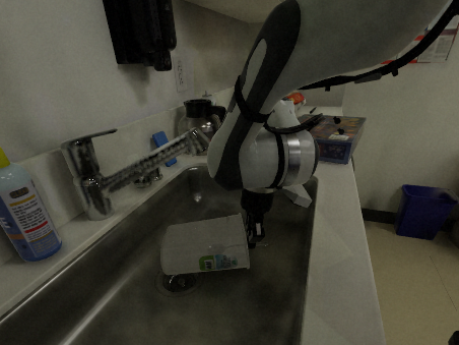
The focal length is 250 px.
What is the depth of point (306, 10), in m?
0.212
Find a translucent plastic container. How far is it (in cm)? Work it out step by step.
Position in the image: (201, 250)
Opposite edges: (161, 247), (246, 240)
Span in pixels = √((246 − 161)² + (247 − 240)²) = 85 px
Real span ≈ 19.8 cm
Distance from the camera = focal length × real span ÷ span in pixels = 250 × 19.8 ÷ 85 = 58.2 cm
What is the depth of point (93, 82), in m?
0.588
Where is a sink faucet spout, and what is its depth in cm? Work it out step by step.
Position in the image: (173, 148)
Opposite edges: (99, 194), (206, 135)
Span in pixels = √((206 − 99)² + (194 − 135)²) = 122 px
Real span ≈ 26.1 cm
Distance from the camera = focal length × real span ÷ span in pixels = 250 × 26.1 ÷ 122 = 53.5 cm
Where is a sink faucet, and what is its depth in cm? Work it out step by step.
Position in the image: (80, 146)
Opposite edges: (87, 134), (99, 182)
Span in pixels = √((99 − 87)² + (182 − 134)²) = 49 px
Real span ≈ 10.1 cm
Distance from the camera = focal length × real span ÷ span in pixels = 250 × 10.1 ÷ 49 = 51.5 cm
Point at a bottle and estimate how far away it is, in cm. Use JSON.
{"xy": [5, 184], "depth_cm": 37.7}
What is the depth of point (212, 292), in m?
0.567
